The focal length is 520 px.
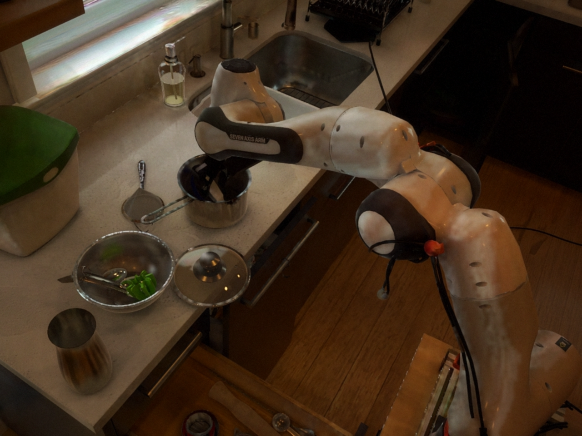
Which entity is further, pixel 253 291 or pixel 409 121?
pixel 409 121

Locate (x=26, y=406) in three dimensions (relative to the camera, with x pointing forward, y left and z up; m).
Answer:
(1.290, 0.657, -0.470)

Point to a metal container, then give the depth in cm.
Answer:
[87, 365], 88.3 cm

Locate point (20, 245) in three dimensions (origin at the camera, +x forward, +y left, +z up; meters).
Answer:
(1.104, 0.576, -0.059)

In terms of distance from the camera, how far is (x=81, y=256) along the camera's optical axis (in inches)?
41.71

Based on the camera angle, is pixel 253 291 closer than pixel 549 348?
No

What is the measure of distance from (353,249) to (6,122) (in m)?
1.671

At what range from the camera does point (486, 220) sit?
69.8 centimetres

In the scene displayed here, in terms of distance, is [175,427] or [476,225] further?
[175,427]

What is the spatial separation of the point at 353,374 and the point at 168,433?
96.8cm

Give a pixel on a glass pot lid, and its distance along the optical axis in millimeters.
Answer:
(212, 269), 1116 millimeters

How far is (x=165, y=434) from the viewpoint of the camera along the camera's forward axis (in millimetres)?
1208

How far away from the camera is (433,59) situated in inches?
81.59

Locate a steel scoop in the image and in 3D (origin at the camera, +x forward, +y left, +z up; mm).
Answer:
(281, 420), at (1253, 24, -490)

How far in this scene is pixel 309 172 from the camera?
1.422 m

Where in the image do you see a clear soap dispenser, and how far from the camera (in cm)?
(168,70), 147.5 cm

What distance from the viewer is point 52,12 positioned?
85.8 centimetres

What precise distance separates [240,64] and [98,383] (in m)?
0.647

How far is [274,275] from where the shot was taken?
126.0 centimetres

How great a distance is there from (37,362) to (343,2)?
1749 millimetres

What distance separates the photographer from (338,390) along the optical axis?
77.38 inches
